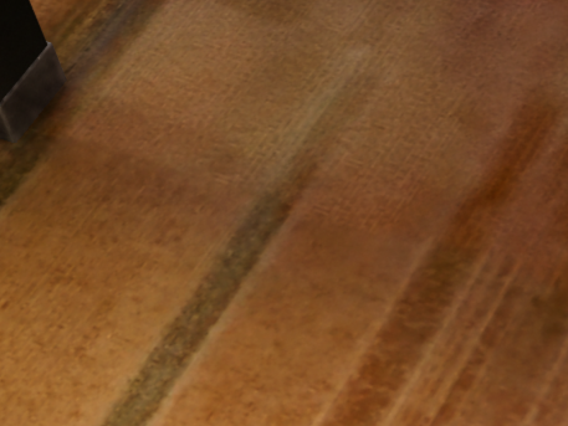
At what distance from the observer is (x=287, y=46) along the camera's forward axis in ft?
6.700

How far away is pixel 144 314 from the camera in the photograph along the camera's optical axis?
182.9 centimetres

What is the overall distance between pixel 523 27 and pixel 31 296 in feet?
2.049

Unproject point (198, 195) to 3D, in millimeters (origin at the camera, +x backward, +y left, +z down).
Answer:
(-1920, 93, -19)

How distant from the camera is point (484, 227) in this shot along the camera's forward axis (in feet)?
5.942

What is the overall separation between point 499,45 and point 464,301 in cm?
36.0

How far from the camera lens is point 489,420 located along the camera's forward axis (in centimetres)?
166.1

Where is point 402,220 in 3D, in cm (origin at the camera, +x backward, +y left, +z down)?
(-184.0, -12.4, 0.8)

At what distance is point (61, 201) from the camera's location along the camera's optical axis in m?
1.955

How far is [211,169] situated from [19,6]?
28.2 cm

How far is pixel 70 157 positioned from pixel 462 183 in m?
0.453

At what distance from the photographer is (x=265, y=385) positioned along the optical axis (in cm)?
174.0

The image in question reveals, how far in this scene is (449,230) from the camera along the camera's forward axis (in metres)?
1.818

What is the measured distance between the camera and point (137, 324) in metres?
1.822

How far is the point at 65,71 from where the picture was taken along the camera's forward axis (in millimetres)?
2090

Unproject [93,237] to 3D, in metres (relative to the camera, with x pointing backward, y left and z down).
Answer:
(-1.911, 0.204, 0.026)
